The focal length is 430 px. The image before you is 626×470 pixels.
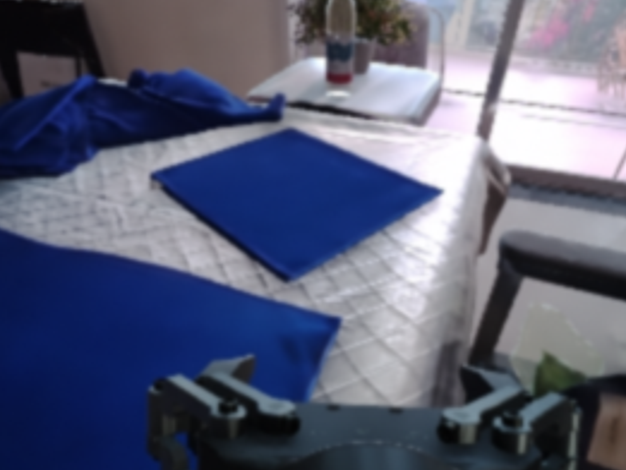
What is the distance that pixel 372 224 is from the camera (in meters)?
0.559

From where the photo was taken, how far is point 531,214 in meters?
1.931

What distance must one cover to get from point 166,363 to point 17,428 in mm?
114

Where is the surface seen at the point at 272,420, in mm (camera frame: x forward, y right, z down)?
(114, -11, 51)

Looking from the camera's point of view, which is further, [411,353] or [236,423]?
[411,353]

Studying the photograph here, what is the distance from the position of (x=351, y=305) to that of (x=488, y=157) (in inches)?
18.36

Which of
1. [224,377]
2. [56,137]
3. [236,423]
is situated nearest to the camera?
[236,423]

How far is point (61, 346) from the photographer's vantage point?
0.402 m

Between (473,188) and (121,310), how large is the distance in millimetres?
521

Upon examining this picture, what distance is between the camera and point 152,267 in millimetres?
497

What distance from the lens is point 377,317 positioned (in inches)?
17.06

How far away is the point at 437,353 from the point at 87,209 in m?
0.499

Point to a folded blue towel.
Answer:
(313, 212)

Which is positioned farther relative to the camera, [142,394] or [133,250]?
[133,250]

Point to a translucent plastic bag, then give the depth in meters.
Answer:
(545, 339), 0.610 meters

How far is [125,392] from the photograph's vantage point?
1.180 feet

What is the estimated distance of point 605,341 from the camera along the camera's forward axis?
1.303 metres

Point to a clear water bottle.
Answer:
[344, 49]

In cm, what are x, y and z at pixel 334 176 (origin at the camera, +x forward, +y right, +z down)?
(66.8, 3.7, -8.6)

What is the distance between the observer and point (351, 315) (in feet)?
1.434
